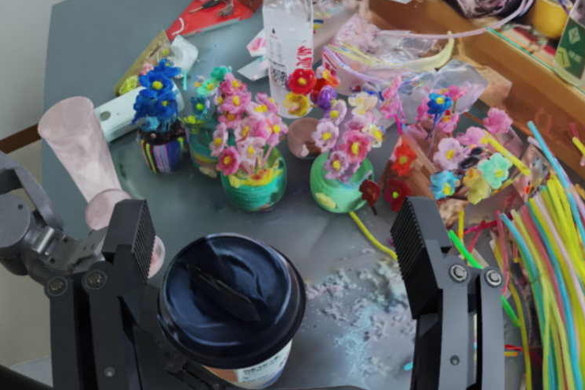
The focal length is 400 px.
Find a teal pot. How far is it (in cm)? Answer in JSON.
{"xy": [249, 161], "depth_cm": 42.1}
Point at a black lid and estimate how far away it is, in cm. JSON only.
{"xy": [213, 297], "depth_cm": 20.8}
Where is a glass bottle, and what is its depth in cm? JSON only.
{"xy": [581, 32], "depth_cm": 30.8}
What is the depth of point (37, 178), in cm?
162.8
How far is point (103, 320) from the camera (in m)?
0.077
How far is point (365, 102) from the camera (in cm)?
41.1
